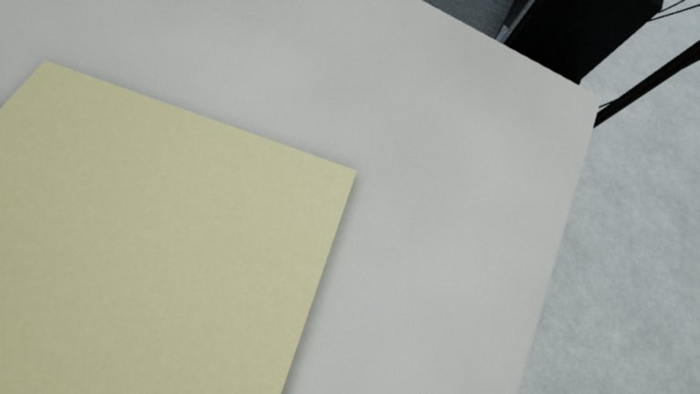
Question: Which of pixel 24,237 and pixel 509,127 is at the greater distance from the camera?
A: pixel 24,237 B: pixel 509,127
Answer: B: pixel 509,127

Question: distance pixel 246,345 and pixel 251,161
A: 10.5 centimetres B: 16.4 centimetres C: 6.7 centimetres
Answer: A: 10.5 centimetres

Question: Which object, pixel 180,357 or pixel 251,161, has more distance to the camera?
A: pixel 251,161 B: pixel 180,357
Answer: A: pixel 251,161

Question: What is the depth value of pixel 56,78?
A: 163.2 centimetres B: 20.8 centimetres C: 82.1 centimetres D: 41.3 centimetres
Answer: B: 20.8 centimetres

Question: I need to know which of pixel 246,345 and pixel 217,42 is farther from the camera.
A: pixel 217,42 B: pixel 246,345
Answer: A: pixel 217,42

